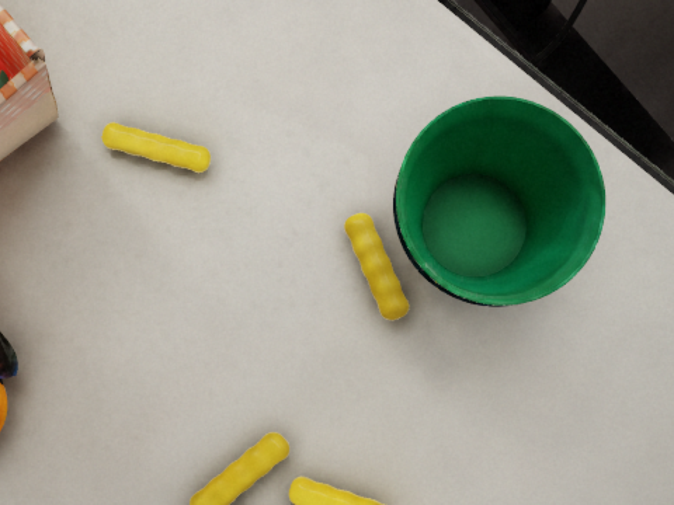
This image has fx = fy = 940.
Query: I'd like the distance from the camera to the yellow toy fry at (180, 153). Measure in mm. Leave out the unit.
Result: 445
Query: Depth estimate for the green cup at (499, 174), please. Measure in mm. Leave out the unit.
Result: 429
Query: camera to point (469, 17) distance pls
Measure in mm. Leave out the unit.
Result: 525
Query: From this vantage point, how far off is point (660, 237), in mm? Leave out the unit.
Result: 447
Query: Along the viewing direction, how far away is point (485, 138), in mm? Leave out the unit.
Result: 397
Query: Where along the depth axis is point (462, 400), counting from the camera, in mm? Leave out the unit.
Result: 441
Query: Depth reading at point (560, 354), in mm? Leave out the unit.
Result: 442
